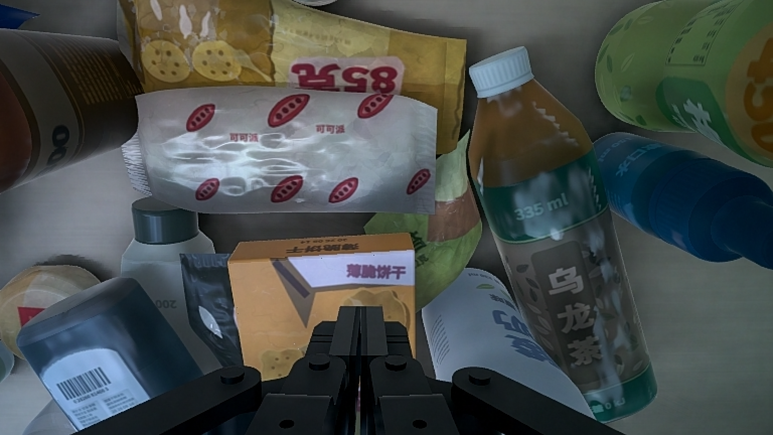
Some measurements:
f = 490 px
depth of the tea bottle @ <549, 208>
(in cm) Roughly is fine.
Its depth is about 24 cm.
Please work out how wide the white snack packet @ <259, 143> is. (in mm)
Just about 63 mm.
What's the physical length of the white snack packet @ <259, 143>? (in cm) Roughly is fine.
It measures roughly 16 cm.
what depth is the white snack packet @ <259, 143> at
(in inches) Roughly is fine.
9 in from the camera.
